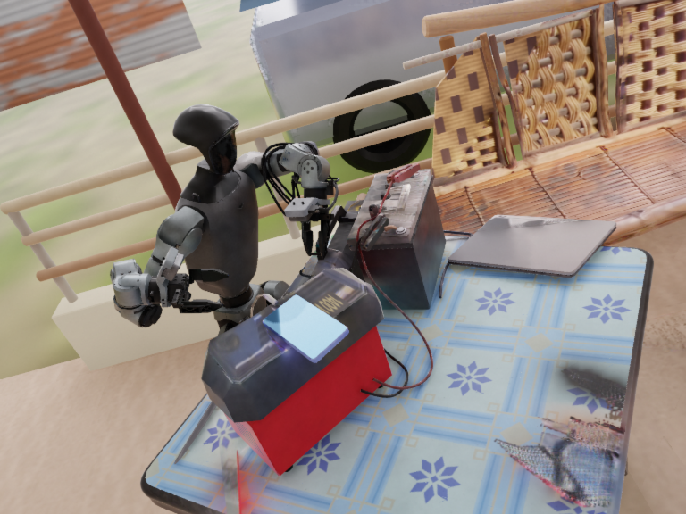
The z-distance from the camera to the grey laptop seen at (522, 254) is 130.1 cm.
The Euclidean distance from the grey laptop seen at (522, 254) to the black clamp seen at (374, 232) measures 38.0 cm.
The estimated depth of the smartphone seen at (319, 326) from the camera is 95.0 cm.
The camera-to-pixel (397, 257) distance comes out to 119.4 cm.
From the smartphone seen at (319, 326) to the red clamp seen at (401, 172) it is 46.1 cm.
